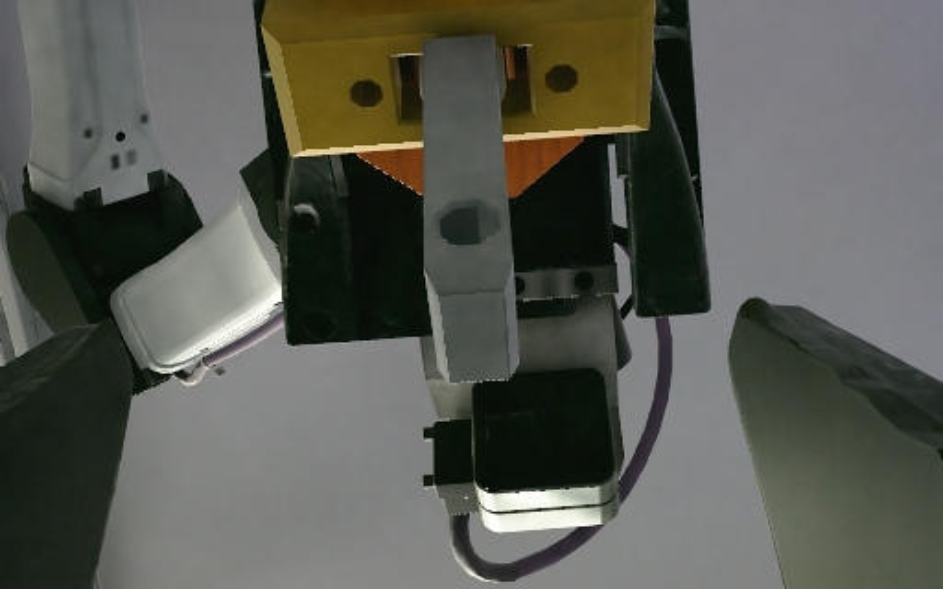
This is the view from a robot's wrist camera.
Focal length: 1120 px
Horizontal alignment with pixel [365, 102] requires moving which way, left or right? left
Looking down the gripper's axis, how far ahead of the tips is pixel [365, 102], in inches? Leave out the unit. 2.4
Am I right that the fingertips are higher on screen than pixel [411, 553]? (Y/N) Y
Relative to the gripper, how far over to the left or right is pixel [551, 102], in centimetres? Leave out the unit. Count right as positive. 2.2
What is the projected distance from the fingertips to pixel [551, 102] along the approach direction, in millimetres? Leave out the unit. 59
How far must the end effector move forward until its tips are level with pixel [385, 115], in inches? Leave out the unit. 2.3
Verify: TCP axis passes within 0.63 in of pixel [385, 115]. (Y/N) N
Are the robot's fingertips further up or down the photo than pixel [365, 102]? down
